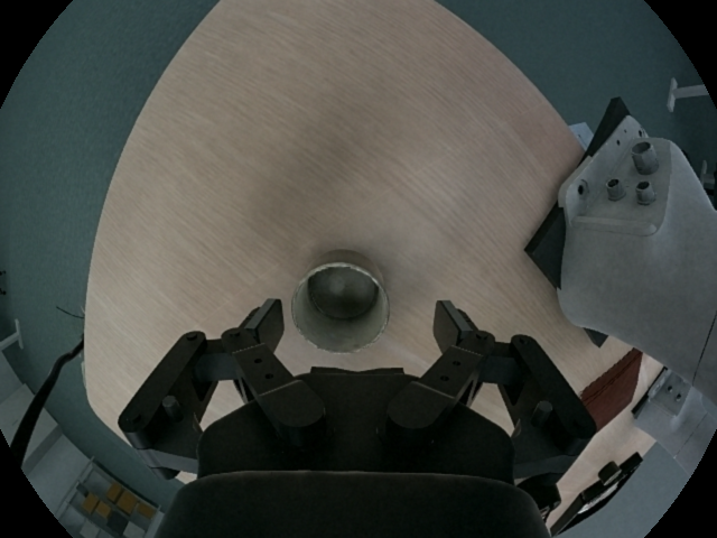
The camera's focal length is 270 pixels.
1. need distance the cup at column 350, row 289 to pixel column 521, row 481
(Unit: cm) Use a full sentence.
The cup at column 350, row 289 and pixel column 521, row 481 are 45.6 centimeters apart.
2. For this image, determine the depth of pixel column 376, row 216. (Unit: cm) Use a full sentence.
Along the camera's viewing axis, pixel column 376, row 216 is 18.0 centimeters out.
3. For this photo, is pixel column 134, row 146 or pixel column 569, row 81 closer to the camera? Use a full sentence.
Between pixel column 134, row 146 and pixel column 569, row 81, the one that comes first in depth is pixel column 134, row 146.
4. In this picture, how far from the camera is the cup at column 350, row 289 (cm)? Use a full sentence.
Measured from the camera, the cup at column 350, row 289 is 18.8 centimeters away.
5. I'd like the distance from the camera to pixel column 521, row 481. (Unit: cm) Use a full sentence.
Pixel column 521, row 481 appears at a camera distance of 29.6 centimeters.
6. Where along the depth axis is pixel column 417, row 250, counting from the camera (cm)? Use a full sentence.
Seen from the camera, pixel column 417, row 250 lies at a depth of 18.7 centimeters.
7. I'd like the distance from the camera to pixel column 157, row 93. (Unit: cm) Use a full sentence.
The camera is separated from pixel column 157, row 93 by 14.5 centimeters.
8. Find the distance between pixel column 469, row 31 and the camera. (Unit: cm) Use a full sentence.
In camera coordinates, pixel column 469, row 31 has a depth of 14.0 centimeters.
